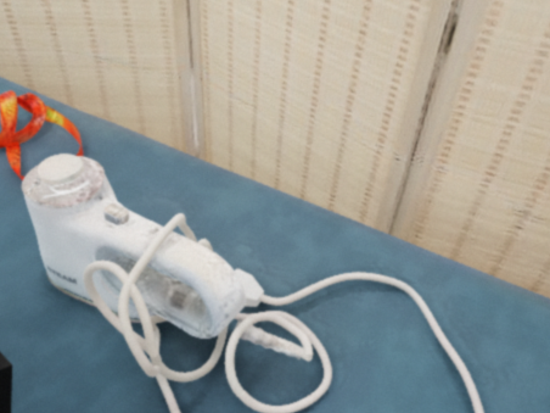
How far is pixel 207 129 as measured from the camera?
103.9 centimetres

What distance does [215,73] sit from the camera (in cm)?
93.7

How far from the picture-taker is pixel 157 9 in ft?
2.980

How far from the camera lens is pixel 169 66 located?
976 mm

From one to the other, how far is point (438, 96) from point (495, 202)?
0.171m

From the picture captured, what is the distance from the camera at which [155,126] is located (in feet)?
3.450

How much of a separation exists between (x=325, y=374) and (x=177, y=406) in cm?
10.8

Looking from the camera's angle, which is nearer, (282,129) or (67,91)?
(282,129)

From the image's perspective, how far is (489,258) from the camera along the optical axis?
2.438 feet

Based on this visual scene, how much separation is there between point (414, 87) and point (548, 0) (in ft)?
0.560

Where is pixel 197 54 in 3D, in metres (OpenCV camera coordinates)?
(-0.141, -0.277, 0.952)

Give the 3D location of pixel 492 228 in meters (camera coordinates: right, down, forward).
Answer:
(0.310, 0.031, 0.713)

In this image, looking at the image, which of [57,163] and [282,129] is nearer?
[57,163]

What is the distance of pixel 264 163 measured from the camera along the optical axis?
0.950 m

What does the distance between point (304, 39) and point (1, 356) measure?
66.9 cm

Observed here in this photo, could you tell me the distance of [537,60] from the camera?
0.567 metres

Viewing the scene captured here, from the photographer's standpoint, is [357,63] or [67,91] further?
[67,91]

